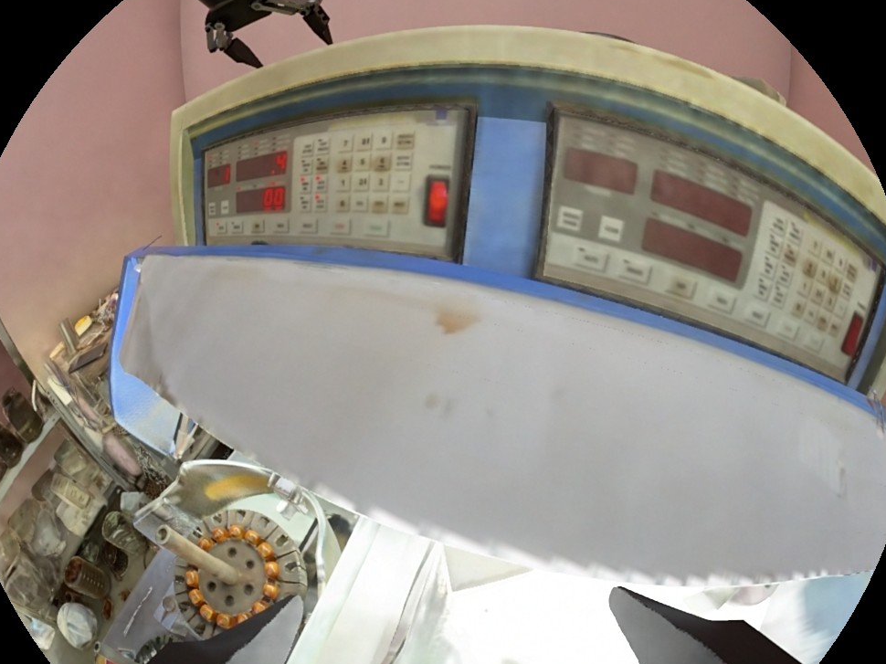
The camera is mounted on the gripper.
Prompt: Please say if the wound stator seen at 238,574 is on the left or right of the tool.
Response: left

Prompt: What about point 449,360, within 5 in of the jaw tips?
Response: yes

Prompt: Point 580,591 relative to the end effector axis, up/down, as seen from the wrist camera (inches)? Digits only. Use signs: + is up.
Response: -1.7

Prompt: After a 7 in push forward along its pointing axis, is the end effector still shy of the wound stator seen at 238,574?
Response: no

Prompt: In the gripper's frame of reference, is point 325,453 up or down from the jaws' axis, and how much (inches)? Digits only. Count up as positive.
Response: 1.3

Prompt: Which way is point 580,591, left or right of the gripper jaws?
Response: right

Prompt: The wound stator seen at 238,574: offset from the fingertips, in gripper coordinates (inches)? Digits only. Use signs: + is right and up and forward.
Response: (-6.0, -3.7, 4.8)

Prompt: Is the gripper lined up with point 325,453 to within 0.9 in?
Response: no

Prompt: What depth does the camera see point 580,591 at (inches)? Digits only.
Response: 4.7

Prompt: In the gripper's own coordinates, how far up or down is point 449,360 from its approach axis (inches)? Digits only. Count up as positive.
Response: 2.4

